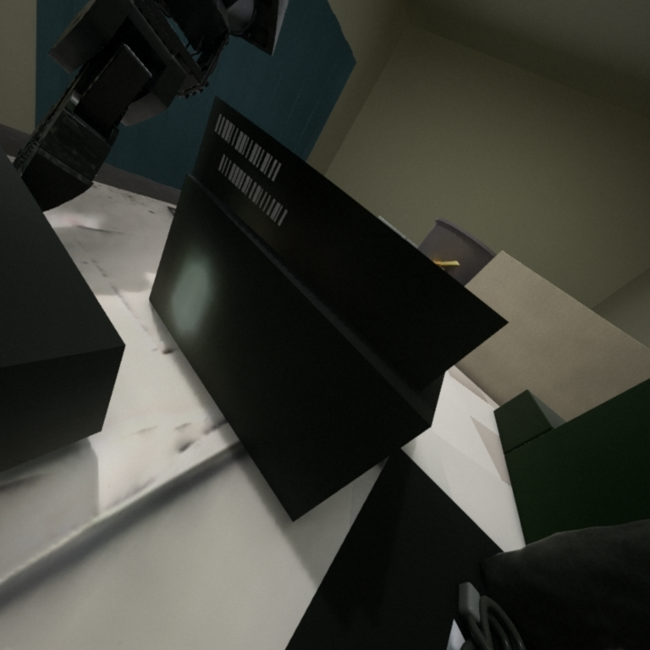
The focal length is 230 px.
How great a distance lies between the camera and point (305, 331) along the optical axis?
0.458 ft

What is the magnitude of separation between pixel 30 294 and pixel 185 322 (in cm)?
11.4

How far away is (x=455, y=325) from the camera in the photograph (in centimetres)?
11.6

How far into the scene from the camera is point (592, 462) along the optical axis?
1.016ft

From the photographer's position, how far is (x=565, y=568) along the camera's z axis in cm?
17.9

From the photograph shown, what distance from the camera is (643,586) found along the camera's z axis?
157mm

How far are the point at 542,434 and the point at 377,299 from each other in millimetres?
512

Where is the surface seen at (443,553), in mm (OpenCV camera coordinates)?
(110, 212, 216)

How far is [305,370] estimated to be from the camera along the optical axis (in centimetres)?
14.3

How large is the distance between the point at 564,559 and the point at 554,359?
64.2cm

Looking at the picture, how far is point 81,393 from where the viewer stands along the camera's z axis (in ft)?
0.331

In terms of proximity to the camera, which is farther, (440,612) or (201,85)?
(201,85)

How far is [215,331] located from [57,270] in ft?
0.299

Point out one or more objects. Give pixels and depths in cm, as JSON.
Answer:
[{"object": "dark green box", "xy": [515, 414], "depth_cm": 53.2}, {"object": "black box", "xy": [221, 310], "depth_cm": 17.8}, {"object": "coiled cable", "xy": [482, 614], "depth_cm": 17.9}]

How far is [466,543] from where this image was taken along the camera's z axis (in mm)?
240

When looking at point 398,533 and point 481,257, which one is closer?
point 398,533

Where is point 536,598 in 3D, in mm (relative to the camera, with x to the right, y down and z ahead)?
(173, 225, 191)

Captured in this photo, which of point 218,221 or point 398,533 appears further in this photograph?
point 398,533
